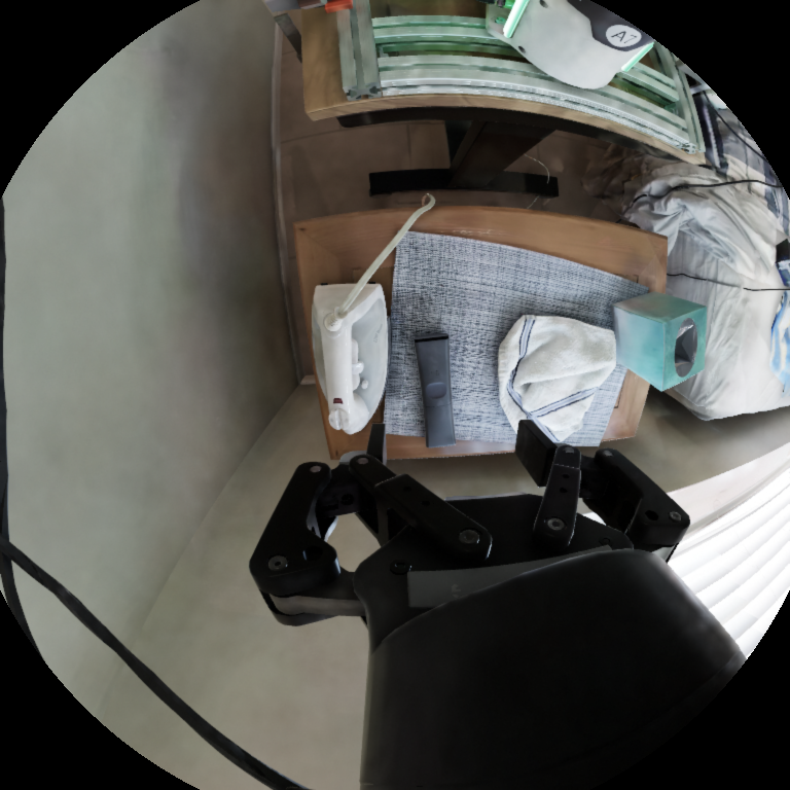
Input: Could you estimate how far the teal tissue box at [673, 329] is from the fingertips of the gripper?
(A) 38.3 centimetres
(B) 66.4 centimetres
(C) 200.2 centimetres
(D) 115.3 centimetres
Output: (A) 38.3 centimetres
Input: Suppose you drive the end effector forward by 20 centimetres. Would you still come up short of point [461, 428]?
(A) Yes
(B) No
Output: (A) Yes
Input: To get my fingers lined up with the iron power cord at [340, 310], which way and how far do I move sideways?
(A) 8.6 centimetres to the left
(B) 8.6 centimetres to the right
Output: (A) 8.6 centimetres to the left
